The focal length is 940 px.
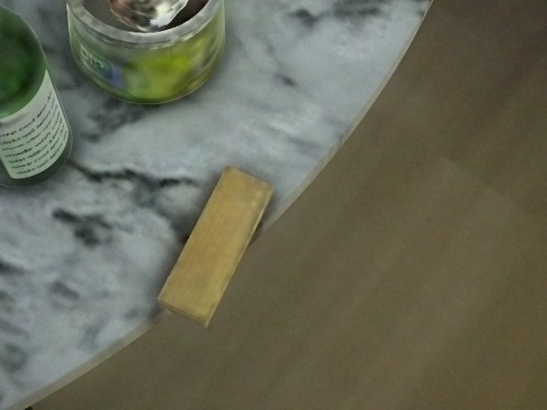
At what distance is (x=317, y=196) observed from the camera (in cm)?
126.9

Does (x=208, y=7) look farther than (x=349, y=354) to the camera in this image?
No

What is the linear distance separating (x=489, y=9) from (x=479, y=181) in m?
0.274

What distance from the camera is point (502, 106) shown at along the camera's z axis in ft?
4.361

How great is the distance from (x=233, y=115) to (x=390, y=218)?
0.803m

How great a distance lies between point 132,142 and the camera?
0.476 m

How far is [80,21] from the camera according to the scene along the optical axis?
1.422ft

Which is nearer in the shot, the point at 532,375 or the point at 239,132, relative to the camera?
the point at 239,132

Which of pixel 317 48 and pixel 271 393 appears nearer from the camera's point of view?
pixel 317 48

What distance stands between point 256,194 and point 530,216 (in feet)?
2.939

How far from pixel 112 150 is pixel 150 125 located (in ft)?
0.077

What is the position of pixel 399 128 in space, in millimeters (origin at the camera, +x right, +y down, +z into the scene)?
(176, -107, 1309)

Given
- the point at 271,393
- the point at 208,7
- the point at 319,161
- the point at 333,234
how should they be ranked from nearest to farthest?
1. the point at 208,7
2. the point at 319,161
3. the point at 271,393
4. the point at 333,234

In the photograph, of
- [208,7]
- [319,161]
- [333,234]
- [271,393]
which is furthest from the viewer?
[333,234]

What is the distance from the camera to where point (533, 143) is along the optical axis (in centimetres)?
131.2

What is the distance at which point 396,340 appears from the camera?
1207 millimetres

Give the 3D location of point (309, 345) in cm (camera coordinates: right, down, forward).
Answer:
(4.6, 18.0, 120.0)

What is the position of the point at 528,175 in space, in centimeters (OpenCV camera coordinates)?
(35.2, -4.1, 129.5)

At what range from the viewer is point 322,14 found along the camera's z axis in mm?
506

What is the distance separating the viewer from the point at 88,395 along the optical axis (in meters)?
1.164

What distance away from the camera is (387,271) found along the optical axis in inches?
48.75

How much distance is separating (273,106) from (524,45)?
968 millimetres

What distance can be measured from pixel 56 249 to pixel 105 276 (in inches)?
1.08
